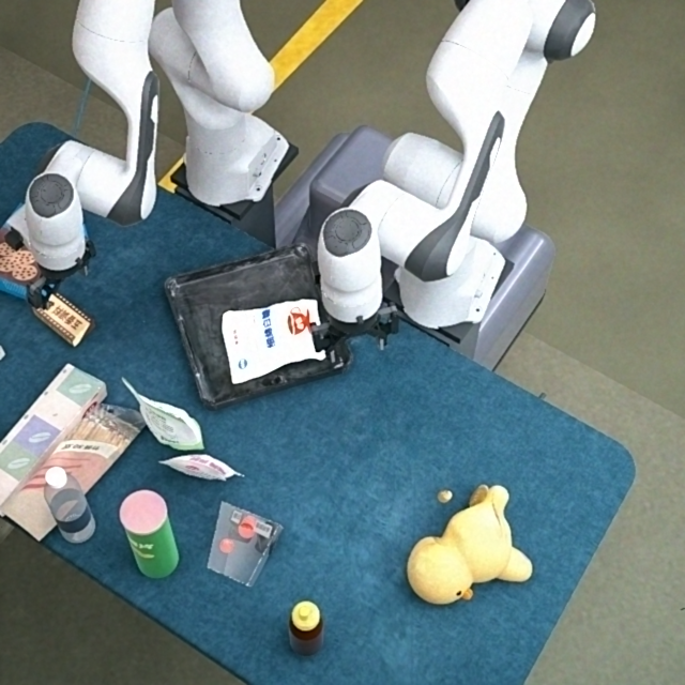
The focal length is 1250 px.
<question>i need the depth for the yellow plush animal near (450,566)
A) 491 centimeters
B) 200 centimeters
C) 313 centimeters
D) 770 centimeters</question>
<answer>B)</answer>
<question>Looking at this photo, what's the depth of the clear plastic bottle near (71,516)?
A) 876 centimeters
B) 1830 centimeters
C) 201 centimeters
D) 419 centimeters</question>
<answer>C)</answer>
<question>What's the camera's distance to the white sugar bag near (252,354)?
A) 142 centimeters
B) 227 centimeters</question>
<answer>B)</answer>
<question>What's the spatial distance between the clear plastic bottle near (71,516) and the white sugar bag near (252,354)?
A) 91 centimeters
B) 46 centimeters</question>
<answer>B)</answer>
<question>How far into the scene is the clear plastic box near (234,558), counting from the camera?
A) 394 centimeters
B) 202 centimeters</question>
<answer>B)</answer>
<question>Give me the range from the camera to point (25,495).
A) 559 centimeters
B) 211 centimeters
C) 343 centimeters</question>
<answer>B)</answer>
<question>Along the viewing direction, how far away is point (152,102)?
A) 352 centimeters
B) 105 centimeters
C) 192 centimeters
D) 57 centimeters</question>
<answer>C)</answer>
